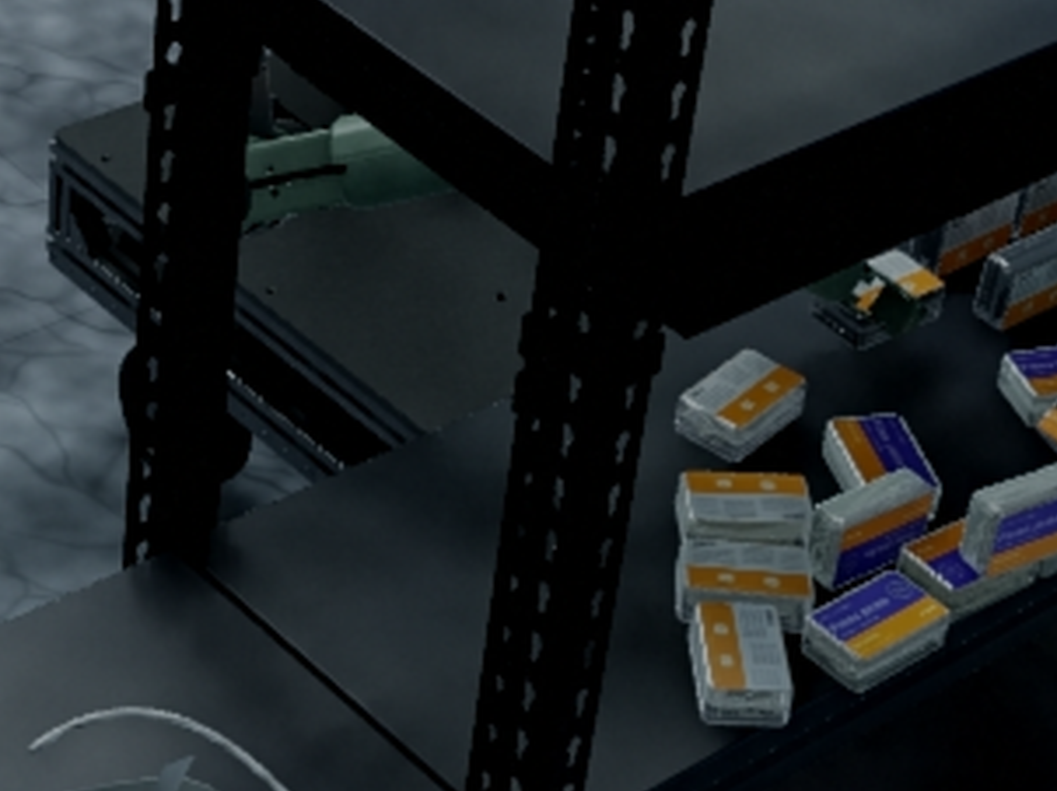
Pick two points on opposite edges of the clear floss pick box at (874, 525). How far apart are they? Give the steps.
True size ~ 9.0 cm
Edges: (812, 552), (930, 502)
Apparent size = sqrt((930 - 812)**2 + (552 - 502)**2) = 128 px
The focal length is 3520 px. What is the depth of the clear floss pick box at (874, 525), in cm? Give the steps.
Depth = focal length * true size / apparent size = 3520 * 9.0 / 128 = 247.5 cm
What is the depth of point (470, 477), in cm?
238.4
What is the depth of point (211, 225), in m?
2.133
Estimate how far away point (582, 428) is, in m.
1.920
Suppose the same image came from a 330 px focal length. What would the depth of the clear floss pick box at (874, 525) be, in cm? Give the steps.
Depth = focal length * true size / apparent size = 330 * 9.0 / 128 = 23.2 cm
